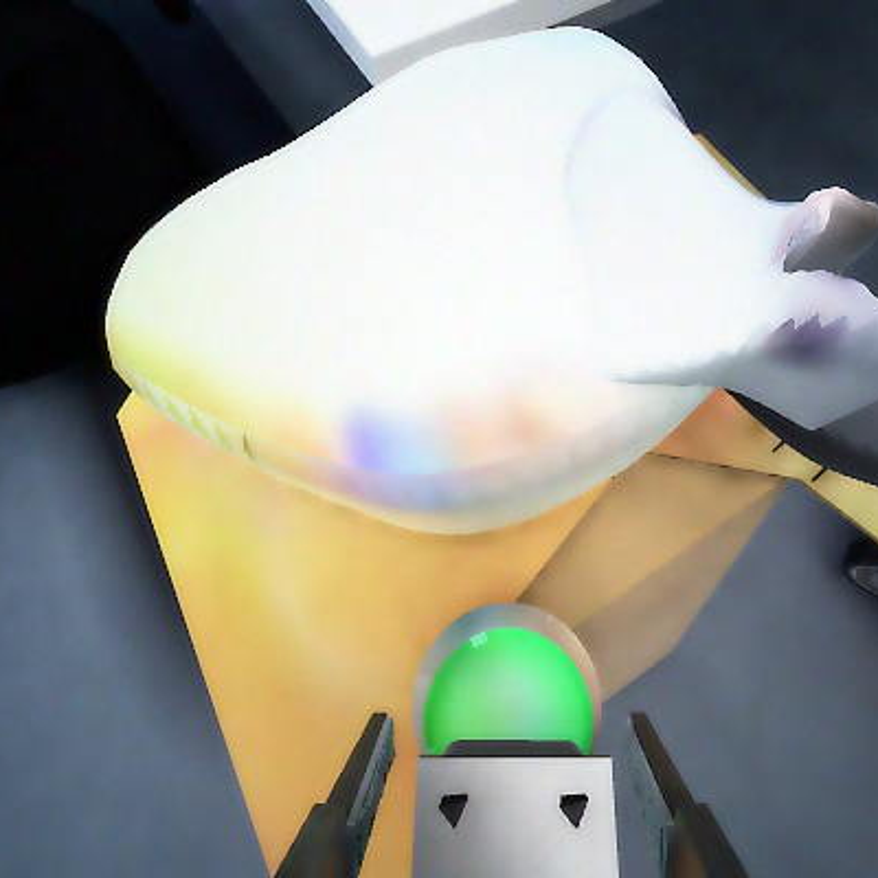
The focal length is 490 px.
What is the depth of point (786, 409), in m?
0.156
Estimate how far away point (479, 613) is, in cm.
18.5
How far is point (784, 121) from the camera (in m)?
1.208
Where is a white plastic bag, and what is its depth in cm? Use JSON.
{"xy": [420, 312], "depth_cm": 15.6}
